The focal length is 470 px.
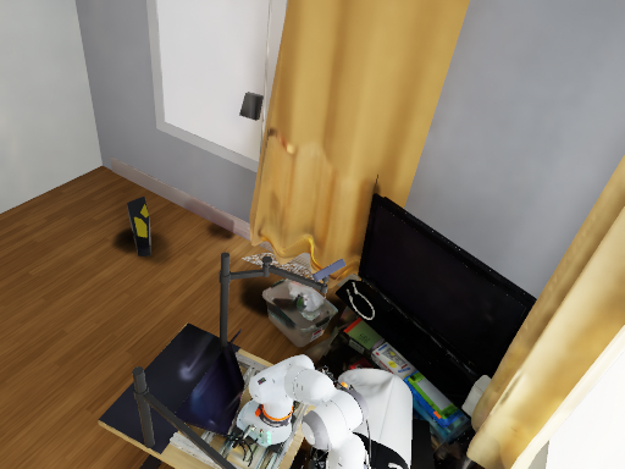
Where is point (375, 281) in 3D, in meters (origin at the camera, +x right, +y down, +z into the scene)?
(0.381, 0.285, 2.823)

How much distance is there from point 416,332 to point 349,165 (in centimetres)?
104.0

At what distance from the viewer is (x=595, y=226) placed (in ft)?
4.496

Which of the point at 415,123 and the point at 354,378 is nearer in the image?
the point at 354,378

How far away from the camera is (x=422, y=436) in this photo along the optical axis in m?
2.300

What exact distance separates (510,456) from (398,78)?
1.842 metres

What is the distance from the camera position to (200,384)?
1.989m

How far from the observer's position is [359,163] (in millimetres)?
2700

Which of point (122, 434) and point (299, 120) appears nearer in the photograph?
point (122, 434)

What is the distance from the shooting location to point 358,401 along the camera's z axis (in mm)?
1417

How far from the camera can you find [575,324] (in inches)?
55.43

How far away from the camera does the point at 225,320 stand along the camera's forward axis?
2.074 m

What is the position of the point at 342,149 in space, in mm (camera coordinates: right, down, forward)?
(172, -488, 2682)

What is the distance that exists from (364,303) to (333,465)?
4.905 ft

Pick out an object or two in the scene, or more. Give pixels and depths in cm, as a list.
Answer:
- dark slab [220,389]: 198.3 cm
- clear tub [281,290]: 335.8 cm
- television [427,276]: 245.7 cm

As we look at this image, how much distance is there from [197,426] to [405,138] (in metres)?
1.751

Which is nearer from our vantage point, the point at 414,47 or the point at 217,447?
the point at 217,447

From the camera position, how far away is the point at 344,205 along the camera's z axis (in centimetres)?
281.7
